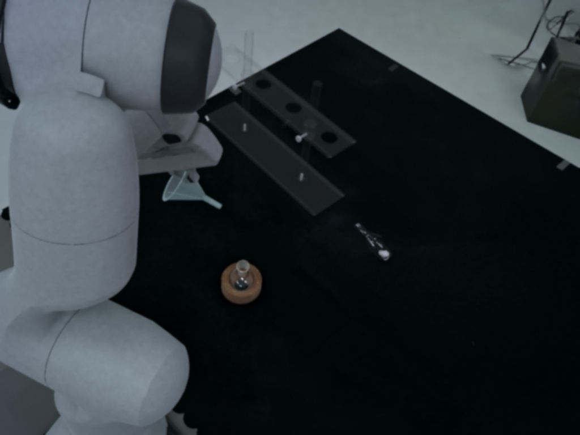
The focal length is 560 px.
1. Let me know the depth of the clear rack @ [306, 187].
128.5 centimeters
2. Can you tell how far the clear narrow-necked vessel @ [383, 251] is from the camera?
118.8 centimeters
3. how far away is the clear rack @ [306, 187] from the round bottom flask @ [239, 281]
32.1 centimeters
